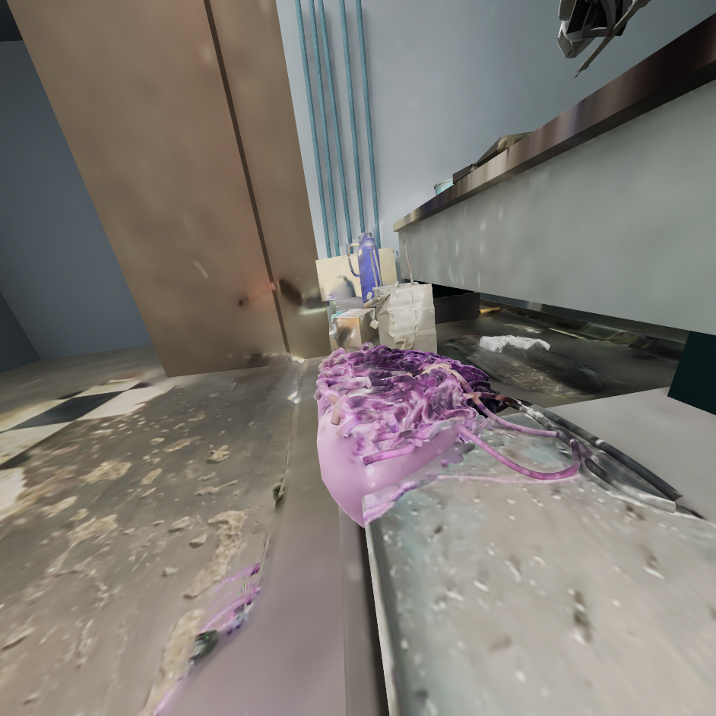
Let me know how far beyond pixel (391, 473) pixel (582, 365) sits along the viewing direction.
Answer: 411 millimetres.
Report the depth value at the crumpled white tissue at (506, 343).
Answer: 782 millimetres.
What is the true 3D distance from pixel (343, 633) to the crumpled white tissue at (506, 343)?
Answer: 790 millimetres.
